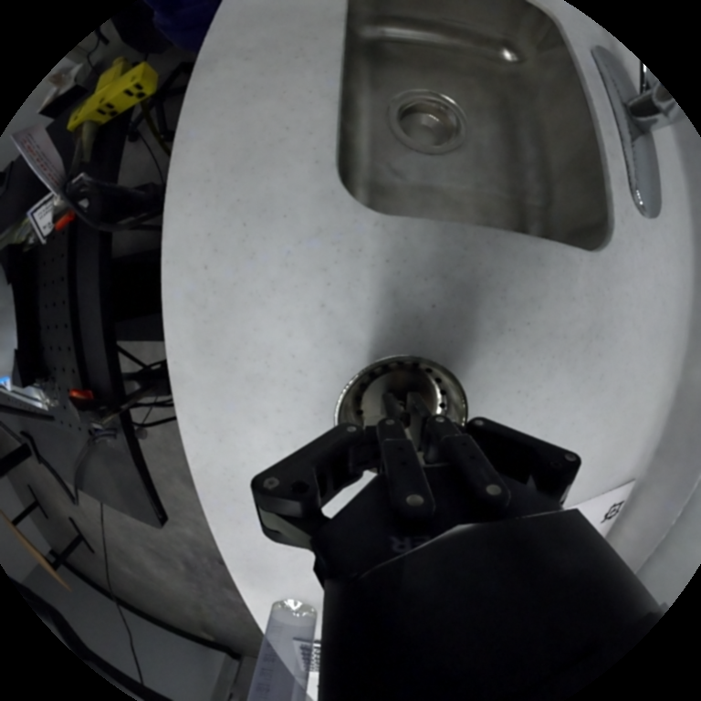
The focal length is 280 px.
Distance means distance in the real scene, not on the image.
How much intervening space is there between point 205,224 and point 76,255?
6.78 inches

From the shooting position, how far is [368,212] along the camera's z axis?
18.4 centimetres

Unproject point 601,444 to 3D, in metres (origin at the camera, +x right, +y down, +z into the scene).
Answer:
(0.291, 0.108, 0.223)

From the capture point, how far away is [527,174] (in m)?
0.291

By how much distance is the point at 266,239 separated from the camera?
19.1cm

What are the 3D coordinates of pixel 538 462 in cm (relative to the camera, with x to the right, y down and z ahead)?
(7.3, 4.4, 8.7)

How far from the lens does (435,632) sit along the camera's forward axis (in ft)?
0.077

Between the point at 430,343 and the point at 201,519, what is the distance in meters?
1.908

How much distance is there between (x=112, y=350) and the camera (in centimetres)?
21.8

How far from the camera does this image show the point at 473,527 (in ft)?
0.134

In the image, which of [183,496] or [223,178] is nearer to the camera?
[223,178]

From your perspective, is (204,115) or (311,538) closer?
(311,538)

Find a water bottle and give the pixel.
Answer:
(298, 618)

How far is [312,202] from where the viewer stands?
0.602 feet

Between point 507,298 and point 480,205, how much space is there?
196 millimetres

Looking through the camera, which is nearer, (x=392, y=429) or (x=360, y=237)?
(x=392, y=429)

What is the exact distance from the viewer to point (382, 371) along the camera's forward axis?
6.75 inches

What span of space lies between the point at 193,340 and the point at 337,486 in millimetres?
174
